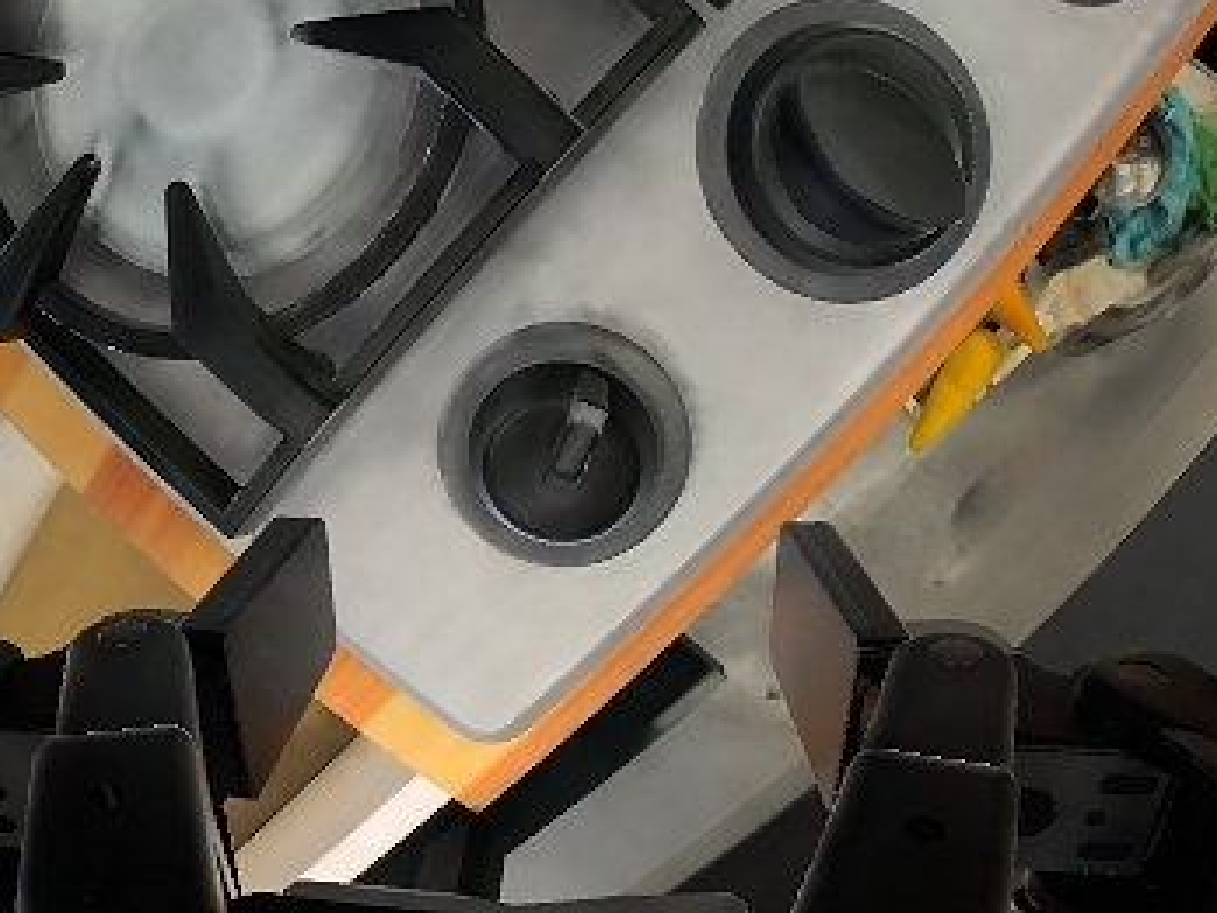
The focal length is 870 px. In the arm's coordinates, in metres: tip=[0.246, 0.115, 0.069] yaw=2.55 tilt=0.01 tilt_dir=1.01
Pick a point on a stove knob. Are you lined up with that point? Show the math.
Stove knob: at (543, 480)
Going straight down, the gripper lands at: (560, 494)
Offset right in the image: about -0.003 m
Offset up in the image: about 0.003 m
Image right, in the arm's axes = (cos(yaw), sin(yaw)) = (cos(2.55), sin(2.55)) = (-0.830, 0.558)
Image up, in the arm's axes = (-sin(yaw), cos(yaw)) = (-0.558, -0.830)
Move = offset right * image right + offset up * image up = -0.003 * (-0.830, 0.558) + 0.003 * (-0.558, -0.830) = (0.001, -0.004) m
New position = tip + move = (0.246, 0.115) + (0.001, -0.004) = (0.247, 0.111) m
Length of the move = sqrt(0.001^2 + (-0.004)^2) = 0.004 m
Lined up (within 0.02 m)? 0.004 < 0.02, so yes
